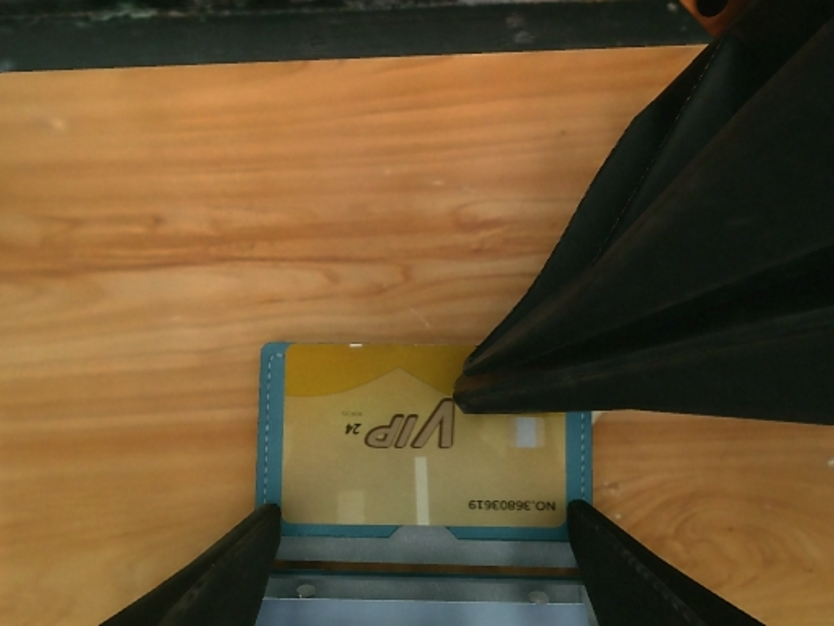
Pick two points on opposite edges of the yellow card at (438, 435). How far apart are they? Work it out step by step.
Actual size ≈ 8.5 cm
Endpoints: (283, 433), (565, 437)
Apparent size = √((565 − 283)² + (437 − 433)²) = 282 px
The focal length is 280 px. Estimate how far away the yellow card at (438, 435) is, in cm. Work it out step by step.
Distance from the camera = focal length × actual size / apparent size = 280 × 8.5 / 282 = 8.4 cm
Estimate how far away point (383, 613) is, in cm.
8.3
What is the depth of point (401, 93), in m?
0.095
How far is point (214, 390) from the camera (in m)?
0.092
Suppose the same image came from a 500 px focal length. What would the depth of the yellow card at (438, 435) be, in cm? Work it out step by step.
Distance from the camera = focal length × actual size / apparent size = 500 × 8.5 / 282 = 15.1 cm
